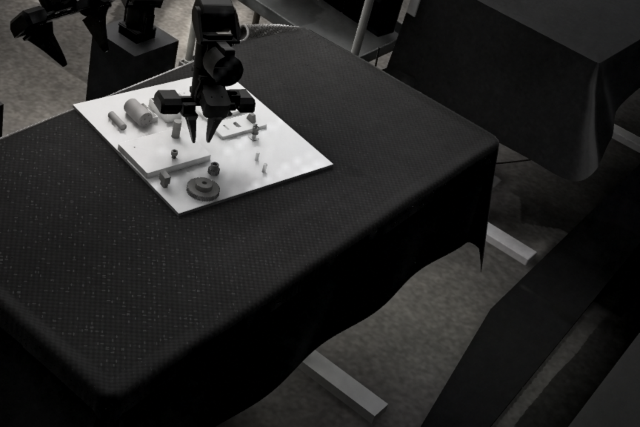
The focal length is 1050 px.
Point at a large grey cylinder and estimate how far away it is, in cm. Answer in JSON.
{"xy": [147, 118], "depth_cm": 209.5}
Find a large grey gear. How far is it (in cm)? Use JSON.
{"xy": [211, 193], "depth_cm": 195.7}
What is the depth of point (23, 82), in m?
3.613
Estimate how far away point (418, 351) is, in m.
2.928
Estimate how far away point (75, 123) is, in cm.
208.0
